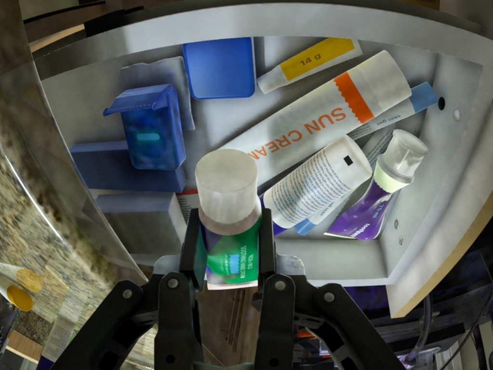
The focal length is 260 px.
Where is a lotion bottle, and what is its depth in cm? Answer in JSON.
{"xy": [286, 200], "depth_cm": 19.1}
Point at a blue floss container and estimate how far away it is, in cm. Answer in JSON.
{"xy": [165, 144], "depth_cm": 17.4}
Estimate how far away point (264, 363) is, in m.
0.065
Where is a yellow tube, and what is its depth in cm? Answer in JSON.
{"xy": [300, 70], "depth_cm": 14.7}
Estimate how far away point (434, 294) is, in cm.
33.6
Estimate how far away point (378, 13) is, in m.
0.086
